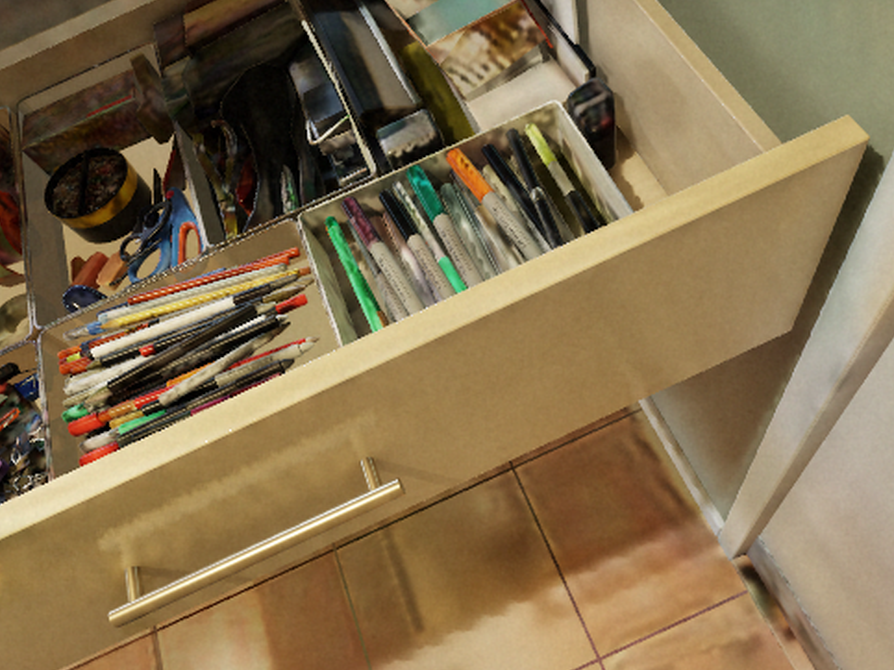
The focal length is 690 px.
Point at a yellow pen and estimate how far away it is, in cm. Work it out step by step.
Pixel: (276, 271)
Edges: (98, 319), (286, 266)
Size in the image = √((286 - 98)² + (319 - 266)²) = 195 px
Physical size ≈ 15.7 cm
Distance = focal length × physical size / size in the image = 690 × 15.7 / 195 = 55.6 cm
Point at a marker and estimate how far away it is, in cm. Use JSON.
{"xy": [409, 228], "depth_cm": 53.0}
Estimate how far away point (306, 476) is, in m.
0.424
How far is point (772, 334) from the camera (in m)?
0.526
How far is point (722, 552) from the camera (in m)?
1.130
